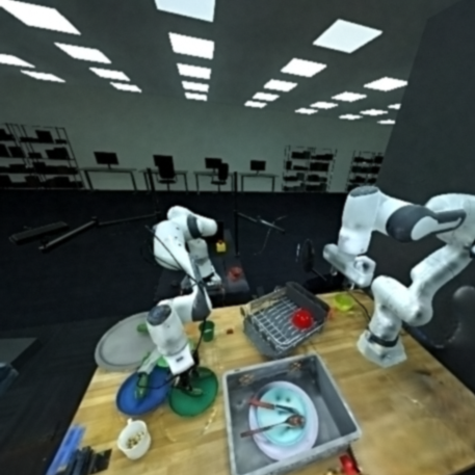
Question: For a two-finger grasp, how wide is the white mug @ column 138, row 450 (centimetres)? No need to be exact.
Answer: 9 centimetres.

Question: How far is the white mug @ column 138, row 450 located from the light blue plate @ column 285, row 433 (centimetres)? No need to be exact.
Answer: 45 centimetres.

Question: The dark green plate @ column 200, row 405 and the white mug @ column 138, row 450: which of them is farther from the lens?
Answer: The dark green plate.

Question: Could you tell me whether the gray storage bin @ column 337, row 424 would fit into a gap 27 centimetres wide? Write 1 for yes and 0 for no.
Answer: 0

